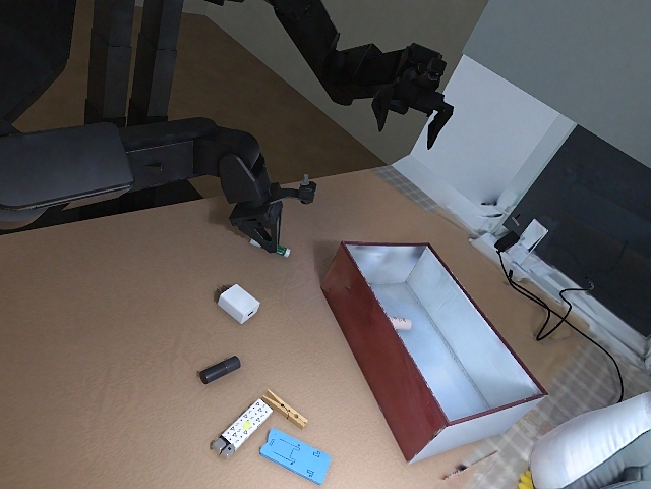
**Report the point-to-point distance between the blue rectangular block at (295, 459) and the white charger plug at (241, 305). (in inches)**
8.7

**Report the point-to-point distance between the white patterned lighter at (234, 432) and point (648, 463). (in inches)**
18.3

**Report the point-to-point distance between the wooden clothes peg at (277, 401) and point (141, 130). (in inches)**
16.0

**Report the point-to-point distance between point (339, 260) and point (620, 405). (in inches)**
16.6

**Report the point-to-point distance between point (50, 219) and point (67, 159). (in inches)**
28.3

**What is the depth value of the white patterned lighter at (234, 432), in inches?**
21.1

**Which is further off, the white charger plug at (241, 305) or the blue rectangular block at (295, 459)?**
white charger plug

